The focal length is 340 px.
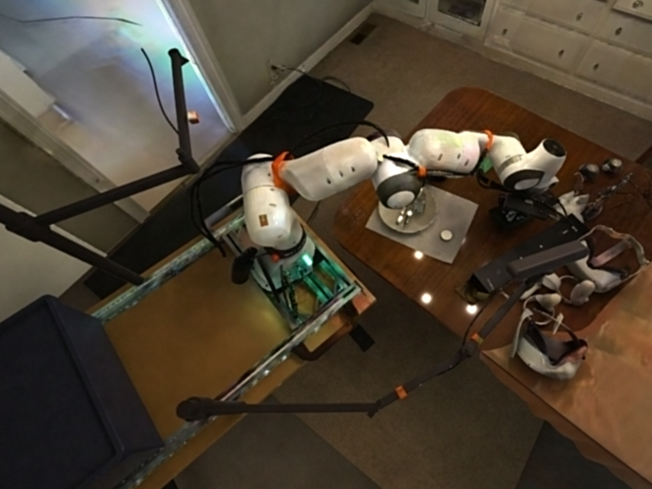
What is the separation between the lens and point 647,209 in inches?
44.60

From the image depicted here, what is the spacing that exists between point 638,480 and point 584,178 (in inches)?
39.16

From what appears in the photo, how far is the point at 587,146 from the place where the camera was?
1.281m

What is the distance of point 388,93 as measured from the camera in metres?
2.666

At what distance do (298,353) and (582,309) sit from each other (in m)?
0.930

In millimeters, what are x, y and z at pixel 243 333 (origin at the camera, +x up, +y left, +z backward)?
(-282, 251, -1150)

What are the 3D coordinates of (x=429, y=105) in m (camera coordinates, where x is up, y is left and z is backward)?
(1.074, -0.814, -2.553)

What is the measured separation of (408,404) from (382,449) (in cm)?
23.9

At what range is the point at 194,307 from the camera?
47.76 inches

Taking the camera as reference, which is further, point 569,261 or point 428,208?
point 428,208

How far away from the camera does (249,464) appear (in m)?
1.745

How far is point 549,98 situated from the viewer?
241.9cm

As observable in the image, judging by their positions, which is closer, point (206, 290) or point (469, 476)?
point (206, 290)

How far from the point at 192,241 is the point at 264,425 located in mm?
1054

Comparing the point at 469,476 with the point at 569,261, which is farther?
the point at 469,476

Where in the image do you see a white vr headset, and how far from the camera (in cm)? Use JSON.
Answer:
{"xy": [567, 352], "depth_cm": 90.7}

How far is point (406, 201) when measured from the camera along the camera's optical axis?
31.69 inches

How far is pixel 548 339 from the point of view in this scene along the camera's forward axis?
975 millimetres
